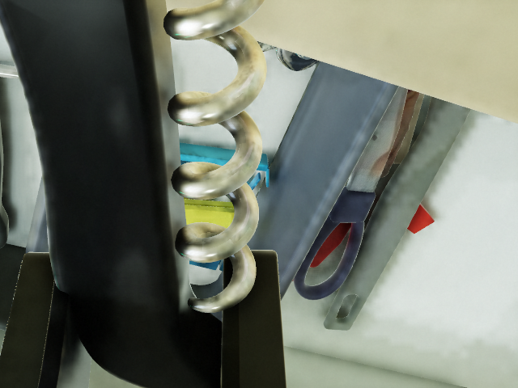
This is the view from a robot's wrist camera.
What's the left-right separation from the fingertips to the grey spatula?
0.110 m to the right
